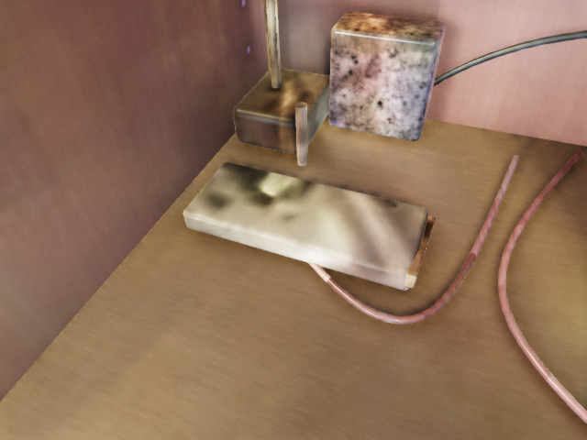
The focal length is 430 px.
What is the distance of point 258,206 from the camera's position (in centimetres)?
24.2

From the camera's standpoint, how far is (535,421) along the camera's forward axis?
17.0 centimetres

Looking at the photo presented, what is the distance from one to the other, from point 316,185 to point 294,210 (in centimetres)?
2.5

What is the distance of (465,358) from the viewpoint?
18.9 cm

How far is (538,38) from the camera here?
264 millimetres

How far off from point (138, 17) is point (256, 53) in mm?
134

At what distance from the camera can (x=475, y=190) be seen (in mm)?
268

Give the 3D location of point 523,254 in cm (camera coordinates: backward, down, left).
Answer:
(-23.0, 1.8, -12.3)

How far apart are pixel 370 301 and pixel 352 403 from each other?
5.2 cm

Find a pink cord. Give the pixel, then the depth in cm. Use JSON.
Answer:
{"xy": [360, 304], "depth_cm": 20.6}

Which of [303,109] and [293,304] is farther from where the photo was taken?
[303,109]

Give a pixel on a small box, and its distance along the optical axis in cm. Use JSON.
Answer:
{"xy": [379, 103], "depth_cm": 29.3}

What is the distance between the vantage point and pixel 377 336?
19.8 cm

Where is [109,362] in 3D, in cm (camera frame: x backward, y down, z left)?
(-19.3, 6.4, 8.3)

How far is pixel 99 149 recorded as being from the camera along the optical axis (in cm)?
20.1

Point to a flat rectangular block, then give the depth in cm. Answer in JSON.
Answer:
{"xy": [351, 228], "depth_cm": 22.8}

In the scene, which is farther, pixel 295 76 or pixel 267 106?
pixel 295 76

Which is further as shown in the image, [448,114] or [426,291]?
[448,114]

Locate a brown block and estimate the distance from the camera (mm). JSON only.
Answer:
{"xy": [268, 119], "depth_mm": 284}

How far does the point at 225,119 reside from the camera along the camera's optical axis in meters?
0.305

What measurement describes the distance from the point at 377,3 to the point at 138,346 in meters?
0.255
